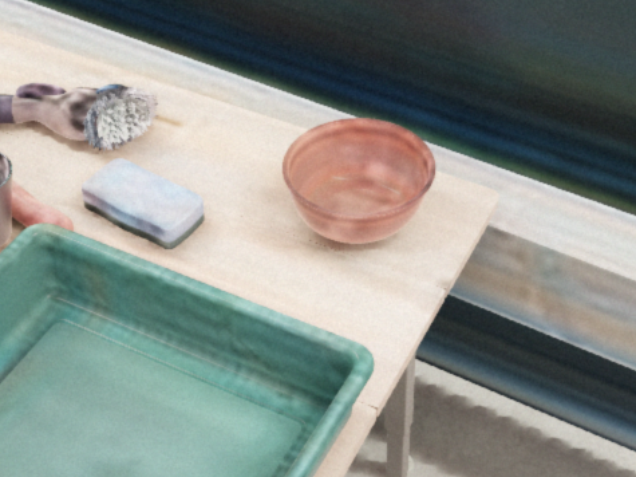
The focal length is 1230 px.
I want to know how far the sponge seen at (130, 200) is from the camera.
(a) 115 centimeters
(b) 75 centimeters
(a)
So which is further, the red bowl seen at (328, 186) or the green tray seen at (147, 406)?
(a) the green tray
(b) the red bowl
(b)
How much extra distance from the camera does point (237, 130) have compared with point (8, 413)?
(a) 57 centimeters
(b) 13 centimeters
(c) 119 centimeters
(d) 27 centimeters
(d)
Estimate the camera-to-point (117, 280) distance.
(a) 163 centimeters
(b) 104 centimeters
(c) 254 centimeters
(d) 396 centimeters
(b)
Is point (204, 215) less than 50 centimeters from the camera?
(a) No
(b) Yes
(a)
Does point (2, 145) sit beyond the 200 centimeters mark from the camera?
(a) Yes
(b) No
(b)
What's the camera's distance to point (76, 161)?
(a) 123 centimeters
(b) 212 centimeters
(a)
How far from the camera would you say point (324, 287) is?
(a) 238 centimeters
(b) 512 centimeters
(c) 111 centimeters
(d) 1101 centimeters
(c)
